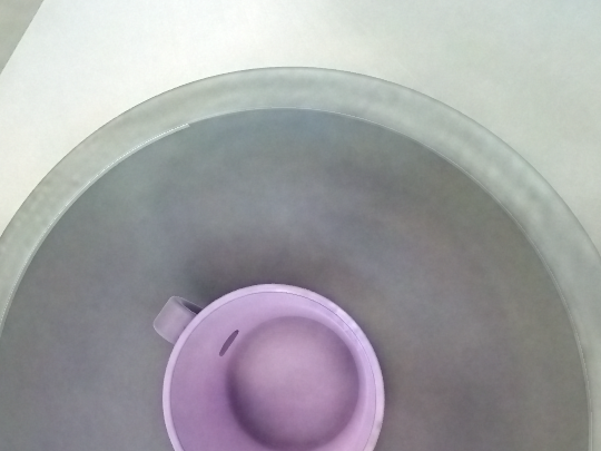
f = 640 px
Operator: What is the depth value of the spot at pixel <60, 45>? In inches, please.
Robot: 6.8 inches
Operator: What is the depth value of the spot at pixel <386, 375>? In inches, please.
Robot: 7.7 inches
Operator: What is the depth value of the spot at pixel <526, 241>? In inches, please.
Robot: 5.6 inches
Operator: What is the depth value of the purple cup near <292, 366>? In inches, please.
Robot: 7.8 inches
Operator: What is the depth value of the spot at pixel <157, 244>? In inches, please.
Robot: 7.6 inches
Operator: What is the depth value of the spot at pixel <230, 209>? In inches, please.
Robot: 7.6 inches
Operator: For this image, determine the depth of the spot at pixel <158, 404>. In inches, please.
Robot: 7.8 inches
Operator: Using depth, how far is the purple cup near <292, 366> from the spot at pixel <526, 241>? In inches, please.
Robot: 3.4 inches
